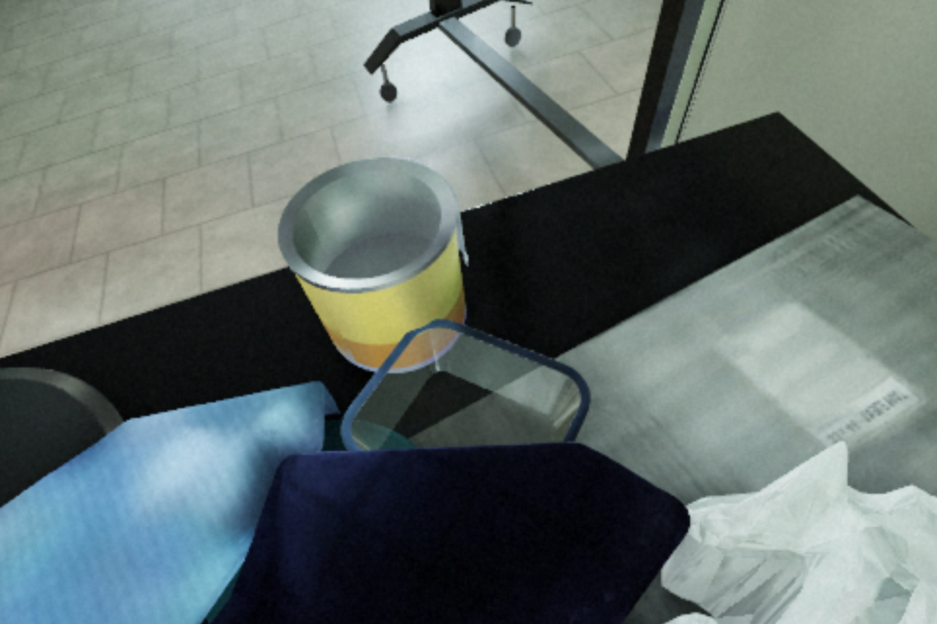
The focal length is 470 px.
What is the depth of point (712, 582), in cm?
15.8
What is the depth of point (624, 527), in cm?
15.1
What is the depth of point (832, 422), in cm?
18.9
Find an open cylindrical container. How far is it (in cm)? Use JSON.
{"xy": [372, 253], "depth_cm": 24.4}
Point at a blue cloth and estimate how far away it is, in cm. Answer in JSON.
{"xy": [70, 609], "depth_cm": 16.5}
